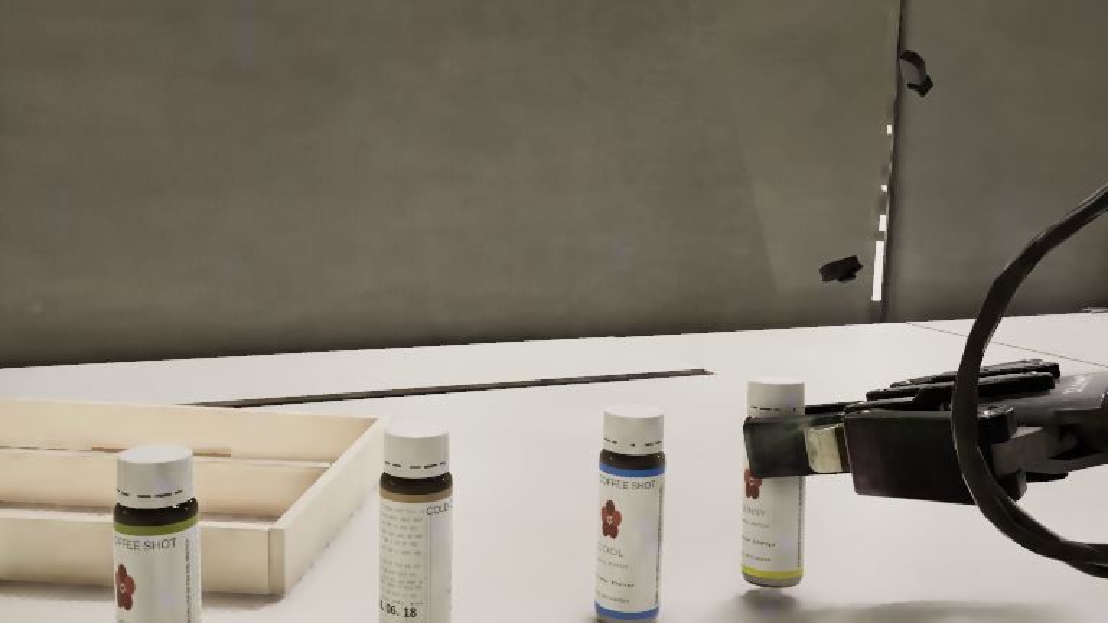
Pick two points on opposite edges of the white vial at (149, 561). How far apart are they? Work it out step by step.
Real span ≈ 2.4 cm
Endpoints: (114, 563), (200, 560)
Apparent span = sqrt((200 - 114)^2 + (563 - 560)^2) = 86 px
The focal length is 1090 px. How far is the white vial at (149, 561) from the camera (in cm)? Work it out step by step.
Distance from the camera = focal length * real span / apparent span = 1090 * 2.4 / 86 = 30.4 cm
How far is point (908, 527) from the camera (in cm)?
50.9
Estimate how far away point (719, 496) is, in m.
0.548
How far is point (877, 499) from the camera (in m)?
0.549
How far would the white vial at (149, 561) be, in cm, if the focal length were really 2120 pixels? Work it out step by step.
Distance from the camera = focal length * real span / apparent span = 2120 * 2.4 / 86 = 59.2 cm
